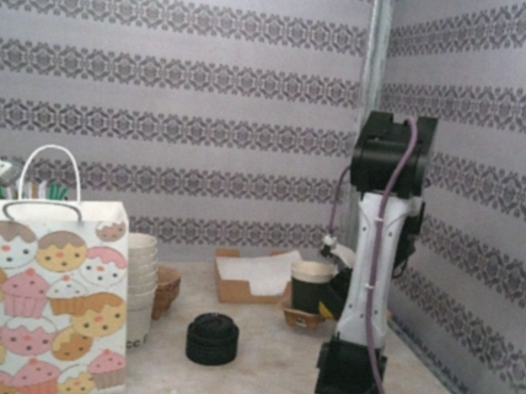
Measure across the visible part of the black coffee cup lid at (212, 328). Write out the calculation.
Actual span ≈ 9.0 cm
Edges: (187, 328), (238, 328)
Apparent span = 238 - 187 = 51 px
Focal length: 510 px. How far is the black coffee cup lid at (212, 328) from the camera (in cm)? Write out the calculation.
Depth = focal length · actual span / apparent span = 510 · 9.0 / 51 = 90.0 cm
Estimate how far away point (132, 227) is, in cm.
133.9
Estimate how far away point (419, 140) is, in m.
0.634
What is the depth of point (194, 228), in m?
1.380
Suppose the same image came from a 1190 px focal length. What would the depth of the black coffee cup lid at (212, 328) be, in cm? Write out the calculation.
Depth = focal length · actual span / apparent span = 1190 · 9.0 / 51 = 210.0 cm
